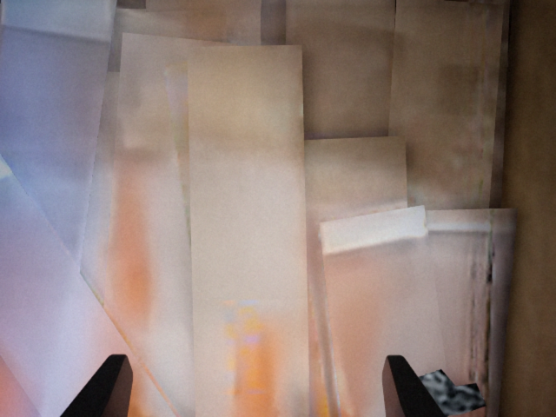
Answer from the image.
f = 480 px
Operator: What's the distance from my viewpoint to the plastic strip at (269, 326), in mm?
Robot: It's 191 mm away.
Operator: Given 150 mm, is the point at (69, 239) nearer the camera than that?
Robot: No
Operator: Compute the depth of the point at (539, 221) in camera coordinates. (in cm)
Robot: The point at (539, 221) sits about 18.2 cm away.
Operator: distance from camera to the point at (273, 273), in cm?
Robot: Depth: 19.0 cm.
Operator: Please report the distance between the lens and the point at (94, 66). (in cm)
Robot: It's roughly 18.7 cm from the lens.
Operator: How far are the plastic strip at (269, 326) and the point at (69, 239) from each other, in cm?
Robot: Close to 8.8 cm.
